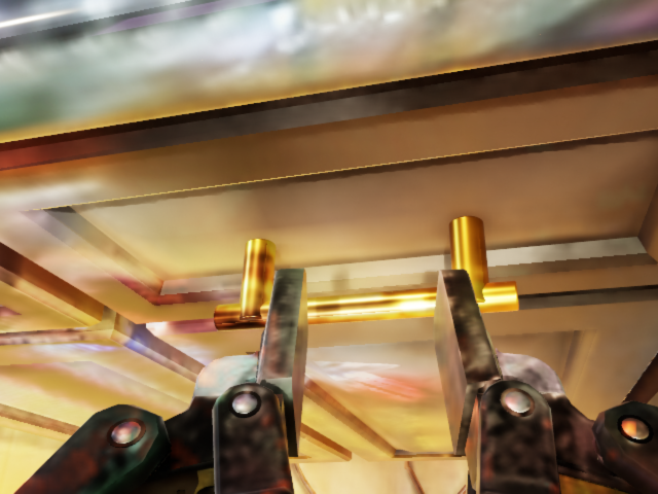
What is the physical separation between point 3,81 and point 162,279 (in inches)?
6.88

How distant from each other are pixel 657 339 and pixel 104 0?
32.3cm

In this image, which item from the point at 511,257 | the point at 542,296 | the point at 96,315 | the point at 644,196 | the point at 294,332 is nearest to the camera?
the point at 294,332

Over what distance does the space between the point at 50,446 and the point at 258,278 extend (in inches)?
41.44

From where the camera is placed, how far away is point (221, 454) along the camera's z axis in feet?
0.319

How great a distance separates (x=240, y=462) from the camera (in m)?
0.096

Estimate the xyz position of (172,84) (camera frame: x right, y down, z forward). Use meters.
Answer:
(-0.032, -0.033, 0.129)

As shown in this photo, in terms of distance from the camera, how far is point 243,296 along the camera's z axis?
0.230m

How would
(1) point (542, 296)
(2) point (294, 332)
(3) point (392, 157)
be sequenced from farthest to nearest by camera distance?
(1) point (542, 296)
(3) point (392, 157)
(2) point (294, 332)

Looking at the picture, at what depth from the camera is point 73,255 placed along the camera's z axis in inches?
9.96

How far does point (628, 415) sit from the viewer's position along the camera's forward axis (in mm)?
102

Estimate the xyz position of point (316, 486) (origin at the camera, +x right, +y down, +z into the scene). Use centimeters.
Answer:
(-2.0, 36.9, 96.0)

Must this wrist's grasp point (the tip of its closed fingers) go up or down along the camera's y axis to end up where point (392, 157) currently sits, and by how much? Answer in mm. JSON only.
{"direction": "up", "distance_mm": 39}

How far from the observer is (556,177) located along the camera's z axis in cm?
19.8

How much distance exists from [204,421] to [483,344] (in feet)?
0.180

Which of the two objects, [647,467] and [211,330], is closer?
[647,467]

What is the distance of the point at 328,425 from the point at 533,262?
0.380m

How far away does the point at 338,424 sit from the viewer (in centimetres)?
58.1

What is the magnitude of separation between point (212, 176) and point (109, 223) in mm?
70

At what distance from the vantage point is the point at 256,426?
0.102m

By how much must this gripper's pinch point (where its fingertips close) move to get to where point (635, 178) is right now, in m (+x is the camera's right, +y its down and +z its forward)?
(0.092, -0.035, 0.053)

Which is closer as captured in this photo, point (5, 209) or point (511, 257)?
point (5, 209)

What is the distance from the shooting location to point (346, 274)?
0.275m

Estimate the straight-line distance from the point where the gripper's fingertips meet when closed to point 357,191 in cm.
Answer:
6.9

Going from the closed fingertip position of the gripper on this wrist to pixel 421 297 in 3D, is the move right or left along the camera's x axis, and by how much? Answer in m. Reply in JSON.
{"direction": "right", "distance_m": 0.021}

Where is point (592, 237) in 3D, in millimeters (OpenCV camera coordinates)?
(105, -4, 246)

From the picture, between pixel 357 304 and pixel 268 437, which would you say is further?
pixel 357 304
